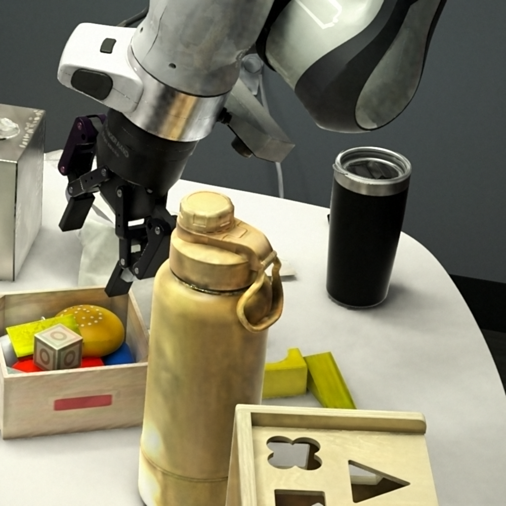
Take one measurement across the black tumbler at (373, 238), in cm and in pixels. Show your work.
True size ≈ 6.7 cm
Edge pixels: (328, 233), (398, 241)
Apparent size = √((398 − 328)² + (241 − 233)²) = 70 px
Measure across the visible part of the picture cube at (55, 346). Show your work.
True size ≈ 4.0 cm
Edge pixels: (33, 346), (82, 348)
Apparent size = √((82 − 33)² + (348 − 346)²) = 49 px
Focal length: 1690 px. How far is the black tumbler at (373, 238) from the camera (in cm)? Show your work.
Distance from the camera = focal length × true size ÷ apparent size = 1690 × 6.7 ÷ 70 = 161.8 cm
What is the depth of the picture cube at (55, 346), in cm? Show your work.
Distance from the camera = focal length × true size ÷ apparent size = 1690 × 4.0 ÷ 49 = 138.0 cm
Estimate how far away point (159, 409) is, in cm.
128.1
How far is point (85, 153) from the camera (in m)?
1.423
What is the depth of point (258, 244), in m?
1.225
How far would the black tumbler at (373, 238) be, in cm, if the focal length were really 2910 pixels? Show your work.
Distance from the camera = focal length × true size ÷ apparent size = 2910 × 6.7 ÷ 70 = 278.5 cm
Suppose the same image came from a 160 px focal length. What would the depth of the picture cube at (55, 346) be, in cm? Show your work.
Distance from the camera = focal length × true size ÷ apparent size = 160 × 4.0 ÷ 49 = 13.1 cm
